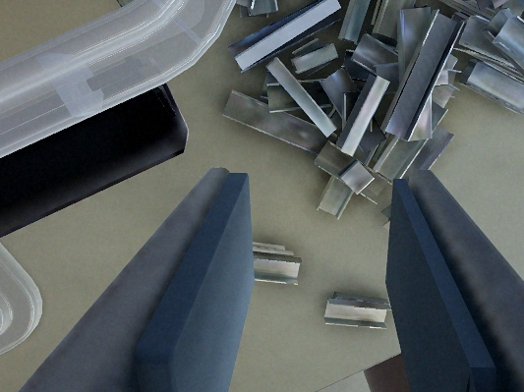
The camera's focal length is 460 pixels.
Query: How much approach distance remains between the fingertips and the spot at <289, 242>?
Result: About 5.7 inches.
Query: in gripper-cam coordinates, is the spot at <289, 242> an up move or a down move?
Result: Down.
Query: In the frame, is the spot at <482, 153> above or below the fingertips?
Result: Above.
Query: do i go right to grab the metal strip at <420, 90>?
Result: Yes.
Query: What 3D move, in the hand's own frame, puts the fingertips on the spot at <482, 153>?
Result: Right 3.4 inches, down 1.5 inches and forward 6.5 inches.
